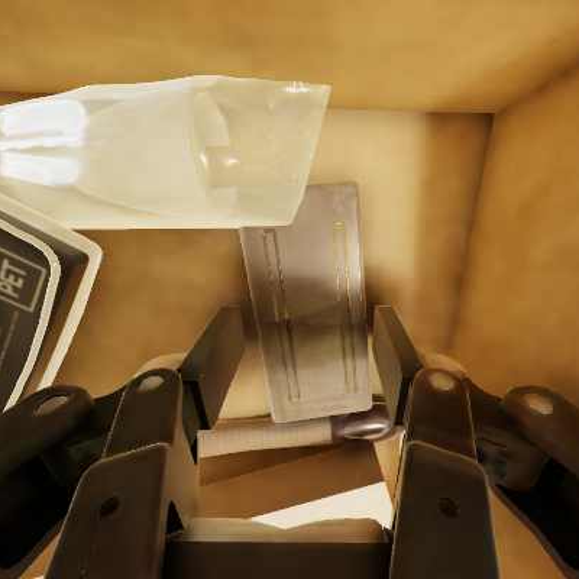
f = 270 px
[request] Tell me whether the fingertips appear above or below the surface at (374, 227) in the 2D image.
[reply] below
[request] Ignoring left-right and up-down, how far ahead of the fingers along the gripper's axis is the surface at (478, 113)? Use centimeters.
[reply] 2.5
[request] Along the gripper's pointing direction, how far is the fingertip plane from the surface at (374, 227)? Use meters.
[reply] 0.014
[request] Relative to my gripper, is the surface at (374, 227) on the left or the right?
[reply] right
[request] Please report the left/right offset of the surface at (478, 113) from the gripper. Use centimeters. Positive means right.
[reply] +6.6
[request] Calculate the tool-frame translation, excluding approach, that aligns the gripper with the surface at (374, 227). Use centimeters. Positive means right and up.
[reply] +2.7, +3.6
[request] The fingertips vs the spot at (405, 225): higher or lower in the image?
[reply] lower
